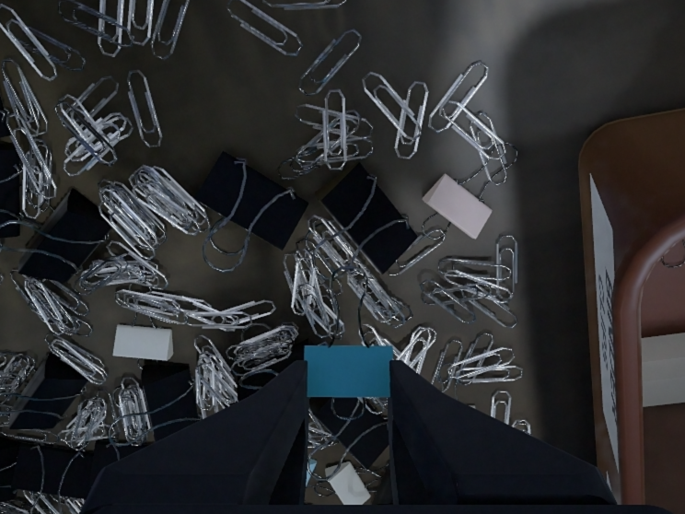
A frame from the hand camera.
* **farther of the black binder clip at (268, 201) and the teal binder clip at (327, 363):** The black binder clip.
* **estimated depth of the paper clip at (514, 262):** 23.3cm.
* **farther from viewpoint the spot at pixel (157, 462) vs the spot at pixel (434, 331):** The spot at pixel (434, 331).
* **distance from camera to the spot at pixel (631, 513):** 7.9cm.
